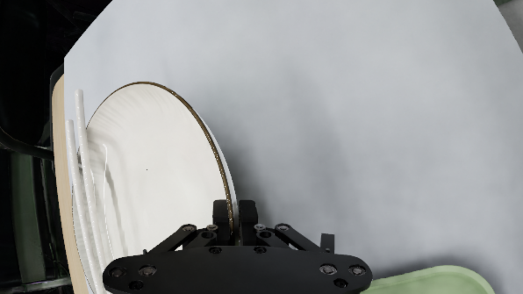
To point directly at the white chopstick seen at x=68, y=127, which way does the arm need to shift in the wrist camera view, upward or downward?
Up
How far to go forward till I'm level with the white chopstick seen at x=68, y=127?
9.8 cm
L/R offset to the white chopstick seen at x=68, y=127 from the tips?
Left: 13.9 cm
